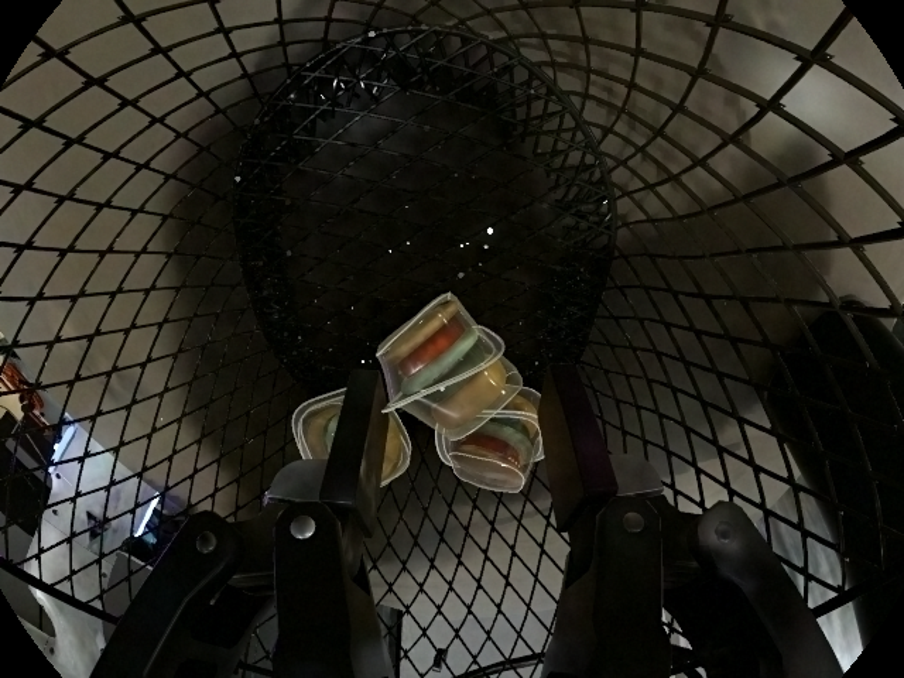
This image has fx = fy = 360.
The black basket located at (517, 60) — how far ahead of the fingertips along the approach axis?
Something like 2.1 centimetres.
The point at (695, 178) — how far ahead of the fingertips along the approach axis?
Something like 2.6 centimetres.
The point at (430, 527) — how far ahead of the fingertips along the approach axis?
Something like 3.0 centimetres.
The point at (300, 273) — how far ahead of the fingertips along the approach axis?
Something like 2.6 centimetres.
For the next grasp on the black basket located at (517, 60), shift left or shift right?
Right for the black basket located at (517, 60).
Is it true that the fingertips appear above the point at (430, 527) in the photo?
Yes.
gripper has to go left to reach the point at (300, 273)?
yes
